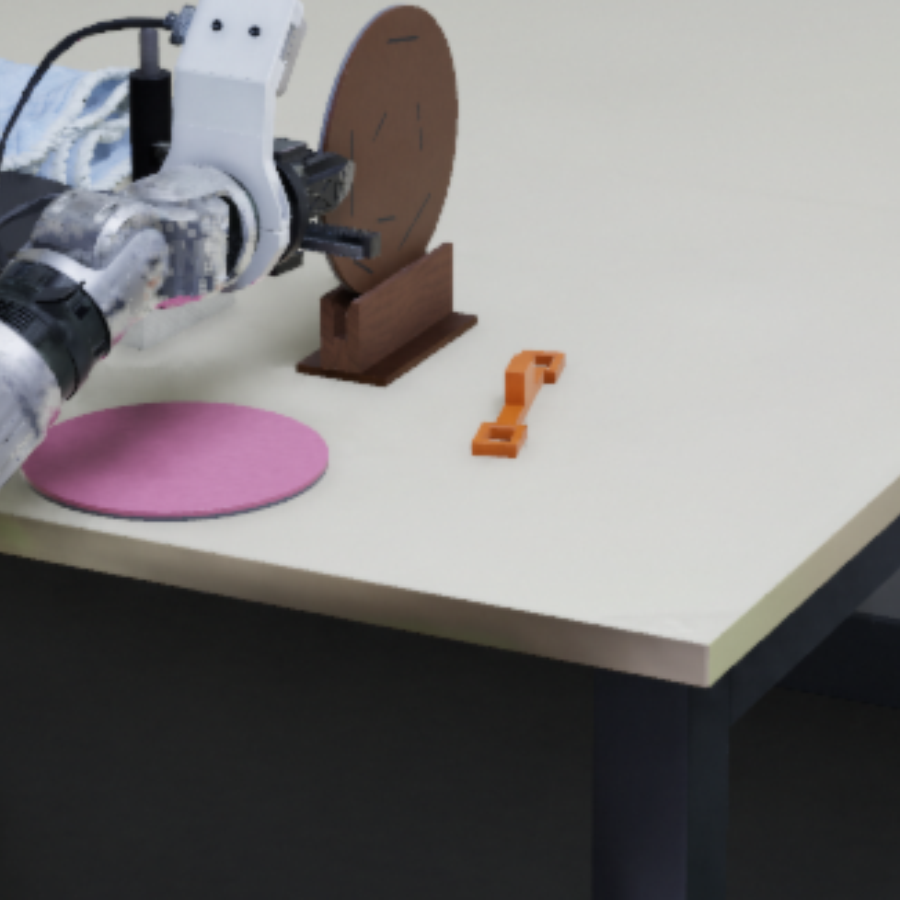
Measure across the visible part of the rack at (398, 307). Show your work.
True size ≈ 4.5 cm
Opposite edges: (367, 293), (402, 375)
Size in pixels = √((402 - 367)² + (375 - 293)²) = 89 px
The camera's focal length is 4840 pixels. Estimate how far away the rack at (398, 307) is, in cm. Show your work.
Depth = focal length × true size / size in pixels = 4840 × 4.5 / 89 = 244.7 cm
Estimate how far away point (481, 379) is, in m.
2.396
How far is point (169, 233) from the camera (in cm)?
216.9
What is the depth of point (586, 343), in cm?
244.3
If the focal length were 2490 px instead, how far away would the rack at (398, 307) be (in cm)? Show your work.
Depth = focal length × true size / size in pixels = 2490 × 4.5 / 89 = 125.9 cm
